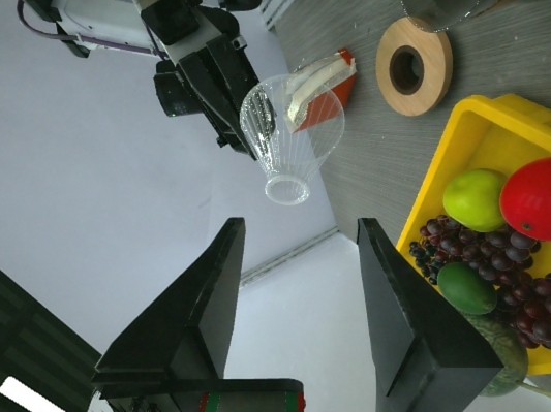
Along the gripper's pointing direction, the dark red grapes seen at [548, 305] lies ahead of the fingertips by 6.0 centimeters.
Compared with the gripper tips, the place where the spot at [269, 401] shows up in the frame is lower.
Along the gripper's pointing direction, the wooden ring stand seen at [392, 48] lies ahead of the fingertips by 28.4 centimeters.
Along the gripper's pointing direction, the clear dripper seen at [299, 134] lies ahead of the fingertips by 7.2 centimeters.
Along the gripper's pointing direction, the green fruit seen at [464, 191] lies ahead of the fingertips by 14.5 centimeters.
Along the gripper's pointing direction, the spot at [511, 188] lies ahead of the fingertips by 9.8 centimeters.
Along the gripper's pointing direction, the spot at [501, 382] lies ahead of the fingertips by 3.5 centimeters.
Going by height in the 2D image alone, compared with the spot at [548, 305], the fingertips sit higher.
